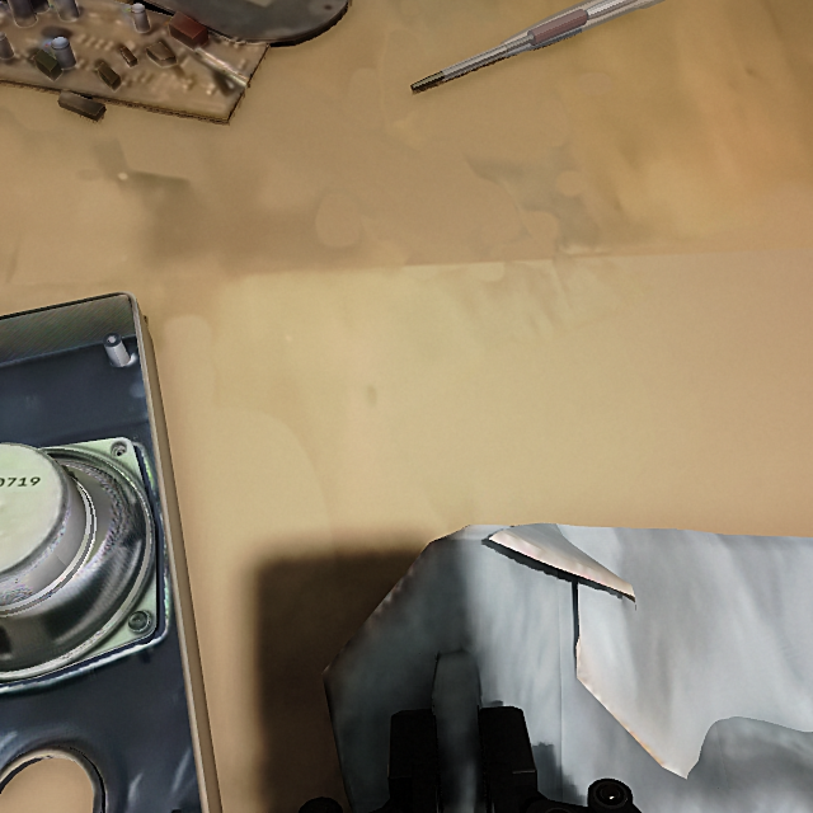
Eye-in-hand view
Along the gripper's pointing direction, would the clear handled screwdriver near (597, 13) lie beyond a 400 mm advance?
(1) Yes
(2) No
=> 2
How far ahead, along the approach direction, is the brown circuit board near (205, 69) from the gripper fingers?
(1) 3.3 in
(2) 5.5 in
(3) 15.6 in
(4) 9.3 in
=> 4
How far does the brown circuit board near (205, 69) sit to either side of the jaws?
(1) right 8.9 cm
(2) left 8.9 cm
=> 2
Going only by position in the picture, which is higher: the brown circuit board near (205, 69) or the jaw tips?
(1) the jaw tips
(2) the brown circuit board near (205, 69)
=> 2
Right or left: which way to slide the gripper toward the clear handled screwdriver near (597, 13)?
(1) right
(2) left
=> 1
